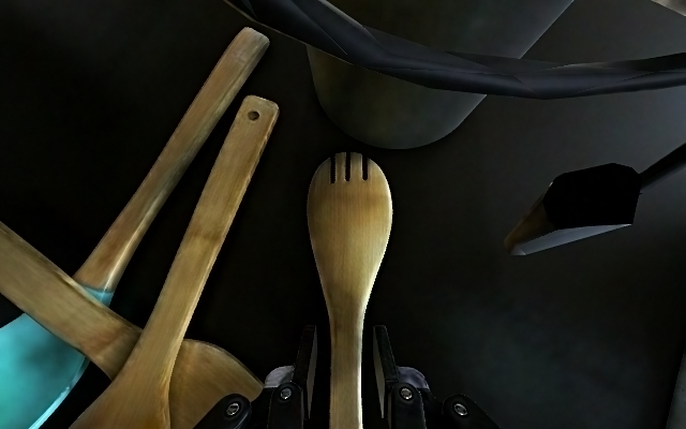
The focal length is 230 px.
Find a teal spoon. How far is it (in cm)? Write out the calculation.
Location: (118, 240)
Opposite edges: (90, 293), (251, 28)
Size in the image = sqrt((251 - 90)^2 + (293 - 28)^2) = 310 px
True size ≈ 21.2 cm
Depth = focal length * true size / size in the image = 230 * 21.2 / 310 = 15.7 cm
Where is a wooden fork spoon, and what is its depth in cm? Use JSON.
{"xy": [343, 240], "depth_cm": 14.6}
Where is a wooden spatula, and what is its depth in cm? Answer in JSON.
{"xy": [167, 325], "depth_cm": 13.0}
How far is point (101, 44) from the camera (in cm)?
18.7
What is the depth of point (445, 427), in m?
0.082
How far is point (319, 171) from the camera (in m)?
0.160
